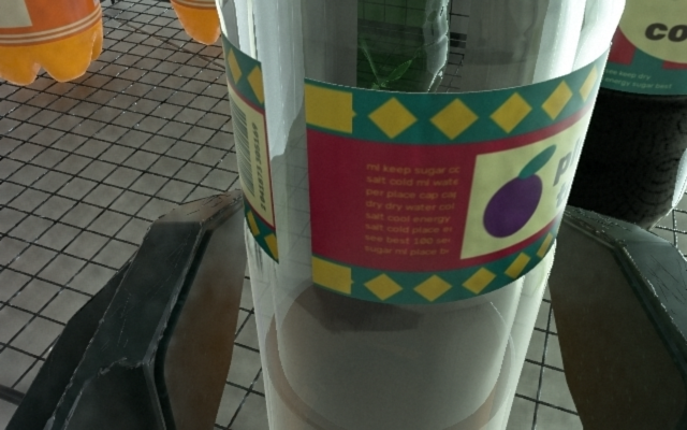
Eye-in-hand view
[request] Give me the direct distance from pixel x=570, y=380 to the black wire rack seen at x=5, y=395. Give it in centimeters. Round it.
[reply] The distance from pixel x=570, y=380 to the black wire rack seen at x=5, y=395 is 15 centimeters.
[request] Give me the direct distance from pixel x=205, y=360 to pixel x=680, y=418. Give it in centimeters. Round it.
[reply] The distance from pixel x=205, y=360 to pixel x=680, y=418 is 6 centimeters.
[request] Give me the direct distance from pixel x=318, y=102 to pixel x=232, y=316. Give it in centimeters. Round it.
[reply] The distance from pixel x=318, y=102 to pixel x=232, y=316 is 5 centimeters.
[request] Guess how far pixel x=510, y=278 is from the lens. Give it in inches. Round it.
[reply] From the viewpoint of this photo, pixel x=510, y=278 is 3 inches away.
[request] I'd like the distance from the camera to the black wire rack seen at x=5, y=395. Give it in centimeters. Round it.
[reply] From the viewpoint of this photo, the black wire rack seen at x=5, y=395 is 16 centimeters away.
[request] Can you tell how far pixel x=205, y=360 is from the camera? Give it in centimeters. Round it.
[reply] From the viewpoint of this photo, pixel x=205, y=360 is 8 centimeters away.
